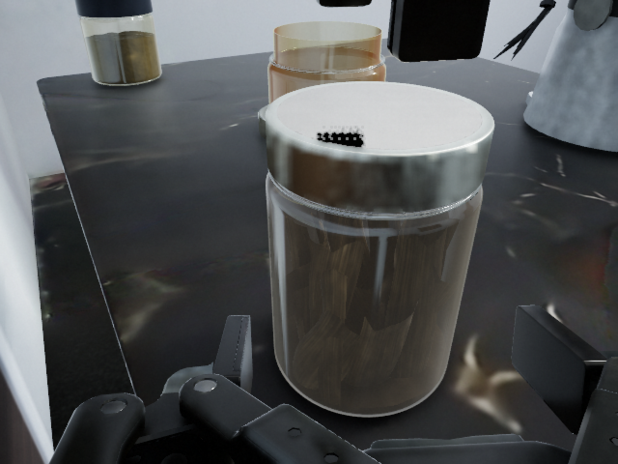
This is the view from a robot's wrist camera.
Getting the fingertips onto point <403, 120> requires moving 1 cm right, 7 cm up and 1 cm forward.
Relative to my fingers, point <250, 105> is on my left.
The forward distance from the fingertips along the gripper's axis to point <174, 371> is 5 cm.
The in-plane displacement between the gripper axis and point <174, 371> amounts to 8 cm left and 4 cm down.
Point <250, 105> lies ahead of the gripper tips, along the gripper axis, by 41 cm.
